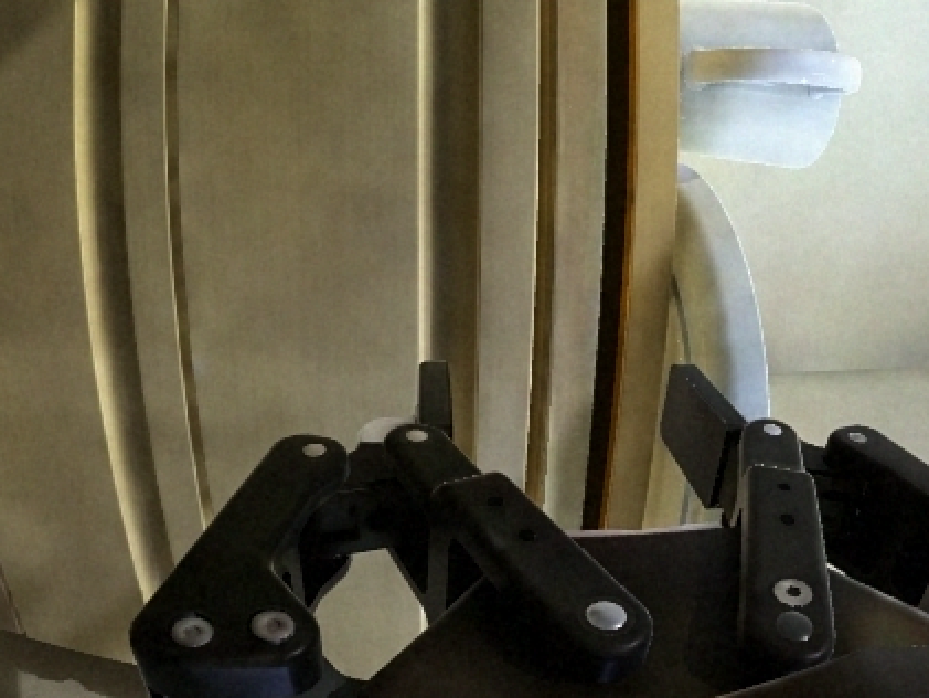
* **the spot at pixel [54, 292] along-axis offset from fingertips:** 8.8 centimetres
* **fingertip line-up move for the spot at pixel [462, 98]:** left 2.2 centimetres, then up 7.3 centimetres
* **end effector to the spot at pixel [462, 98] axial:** 9.5 centimetres
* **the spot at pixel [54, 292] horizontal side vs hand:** left
